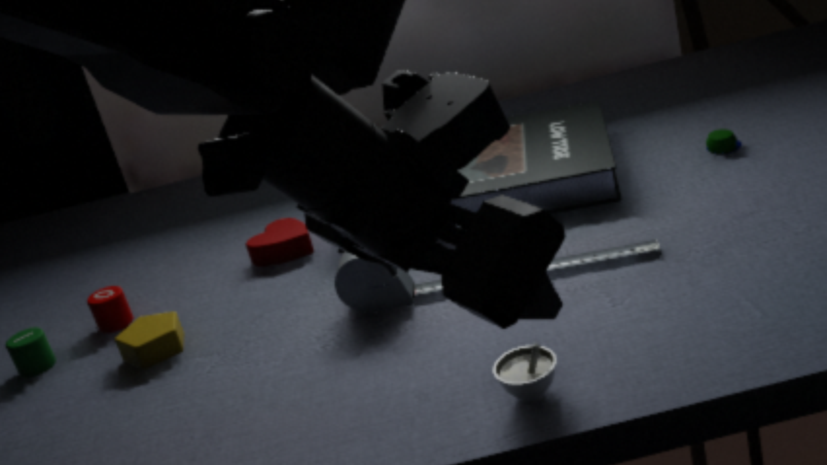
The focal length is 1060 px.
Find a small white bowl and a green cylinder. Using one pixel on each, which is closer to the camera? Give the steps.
Small white bowl: pixel (524, 384), depth ≈ 65.7 cm
Green cylinder: pixel (37, 358), depth ≈ 82.3 cm
Compare the depths: 65.7 < 82.3
Answer: small white bowl
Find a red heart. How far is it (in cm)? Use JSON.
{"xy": [294, 234], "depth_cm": 92.2}
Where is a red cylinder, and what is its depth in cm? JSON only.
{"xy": [115, 302], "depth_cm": 86.1}
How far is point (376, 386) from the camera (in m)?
0.727
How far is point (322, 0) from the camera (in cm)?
53.8
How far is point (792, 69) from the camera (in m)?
1.106
